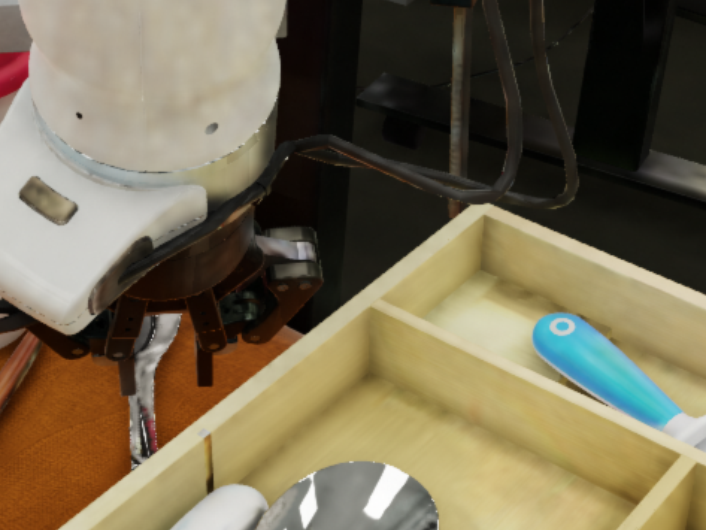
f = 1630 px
What's the camera's distance to the spot at pixel (397,187)?
=> 1.87m
is the spot at pixel (317,336) closer than 0.31m to the camera
Yes or no?
=> no
I'd like the distance from the camera to the spot at pixel (45,108).
=> 0.56m
What's nearer the camera in this picture, the spot at pixel (563,47) or the spot at pixel (702,454)?
=> the spot at pixel (702,454)
Tell me how far into the scene the spot at pixel (479,48) sits, measured from the camera.
=> 2.18m
Give me the range from the camera to the spot at pixel (473,55).
=> 2.16m
